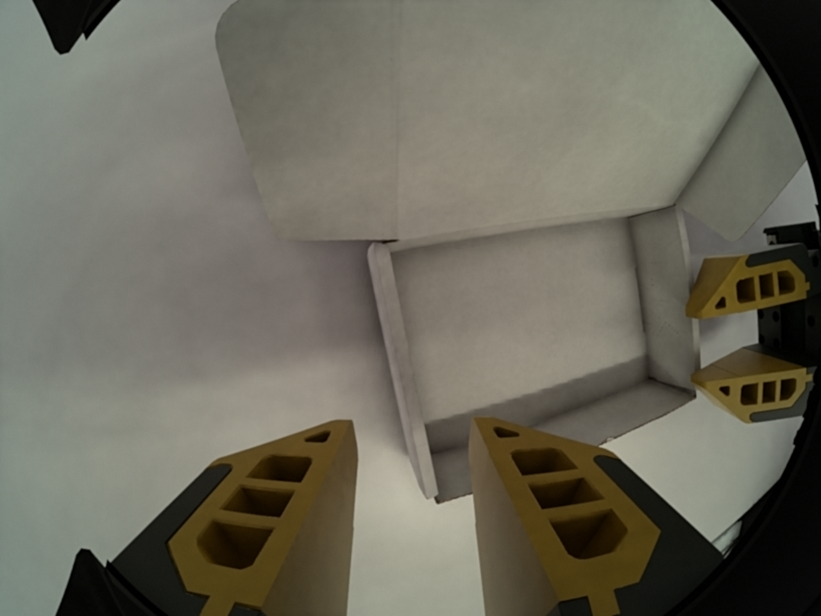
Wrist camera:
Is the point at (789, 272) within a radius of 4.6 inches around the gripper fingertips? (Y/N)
N.
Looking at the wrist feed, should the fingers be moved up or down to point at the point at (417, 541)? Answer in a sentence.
It has to go down to point at the point at (417, 541).
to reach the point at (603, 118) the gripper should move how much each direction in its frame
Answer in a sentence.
I'd say 2.4 inches to the right, 3.2 inches up and 1.8 inches forward.
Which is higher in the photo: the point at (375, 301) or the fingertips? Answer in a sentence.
In the photo, the point at (375, 301) appears higher than the fingertips.
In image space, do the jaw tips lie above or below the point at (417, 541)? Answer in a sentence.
The jaw tips appear above the point at (417, 541) in the picture.
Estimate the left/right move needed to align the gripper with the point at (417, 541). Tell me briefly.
Close to 0.1 inches to the right.
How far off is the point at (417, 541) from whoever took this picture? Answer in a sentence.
The camera is 7.0 inches from the point at (417, 541).
